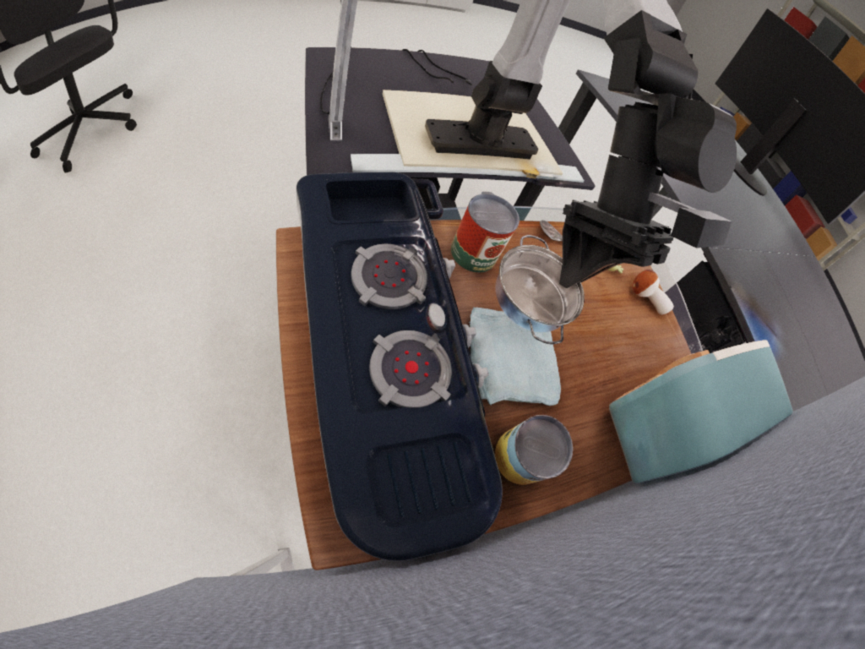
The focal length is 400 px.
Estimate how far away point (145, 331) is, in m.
1.02
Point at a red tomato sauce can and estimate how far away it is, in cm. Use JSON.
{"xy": [481, 222], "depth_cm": 46.5}
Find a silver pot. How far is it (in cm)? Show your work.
Position in the image: (537, 308)
Edge pixels: (503, 256), (571, 321)
Size in the image = √((571 − 503)² + (321 − 256)²) = 94 px
Real size ≈ 9.8 cm
Distance = focal length × real size / size in the image = 400 × 9.8 / 94 = 41.7 cm
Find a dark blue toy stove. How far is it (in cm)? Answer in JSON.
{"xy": [384, 241], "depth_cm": 46.2}
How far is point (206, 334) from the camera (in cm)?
107.2
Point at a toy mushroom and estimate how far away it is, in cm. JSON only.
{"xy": [648, 284], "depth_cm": 55.0}
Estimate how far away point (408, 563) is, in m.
0.33
